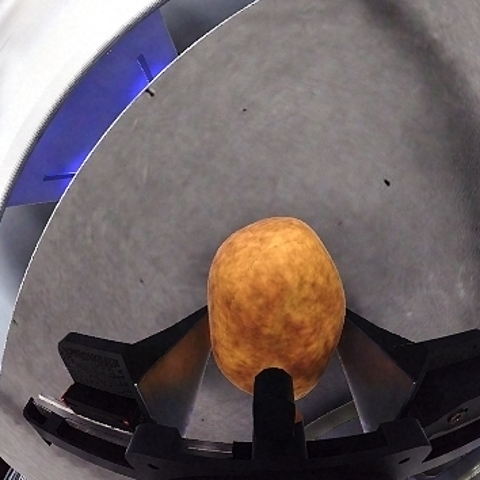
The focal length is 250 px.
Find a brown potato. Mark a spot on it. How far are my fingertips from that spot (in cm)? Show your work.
Where the fingertips would meet: pixel (273, 311), depth: about 13.2 cm
Brown potato: pixel (285, 263), depth: about 8.5 cm
Forward = object depth - fingertip depth = 8.5 - 13.2 = -4.7 cm
Right of the fingertips: about 0.4 cm
Down from the fingertips: about -3.1 cm
Total distance = sqrt(forward^2 + right^2 + down^2) = sqrt((-4.7)^2 + 0.4^2 + (-3.1)^2) = 5.6 cm
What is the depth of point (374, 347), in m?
0.078
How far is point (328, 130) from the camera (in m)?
0.138
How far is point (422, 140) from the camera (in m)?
0.148
